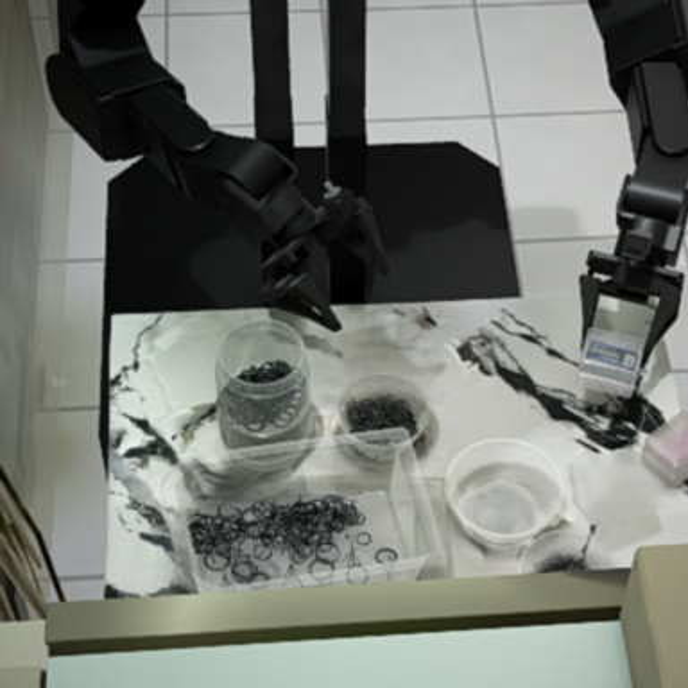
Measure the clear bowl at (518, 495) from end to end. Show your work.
True span: about 12.1 cm
Opposite edges: (444, 490), (564, 490)
Span in the image = 564 - 444 = 120 px
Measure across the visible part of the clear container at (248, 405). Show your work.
True span: about 11.6 cm
Opposite edges: (262, 318), (262, 435)
Span in the image = 435 - 318 = 117 px
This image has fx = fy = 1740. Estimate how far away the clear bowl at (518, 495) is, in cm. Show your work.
Distance from the camera = focal length * true span / span in the image = 1740 * 12.1 / 120 = 175.4 cm
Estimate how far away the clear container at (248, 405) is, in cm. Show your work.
Distance from the camera = focal length * true span / span in the image = 1740 * 11.6 / 117 = 172.5 cm
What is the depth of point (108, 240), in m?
2.585
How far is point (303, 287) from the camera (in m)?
1.789
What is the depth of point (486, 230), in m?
2.638
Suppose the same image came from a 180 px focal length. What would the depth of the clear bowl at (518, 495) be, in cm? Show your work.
Distance from the camera = focal length * true span / span in the image = 180 * 12.1 / 120 = 18.1 cm
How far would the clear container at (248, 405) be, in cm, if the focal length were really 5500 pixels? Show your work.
Distance from the camera = focal length * true span / span in the image = 5500 * 11.6 / 117 = 545.3 cm
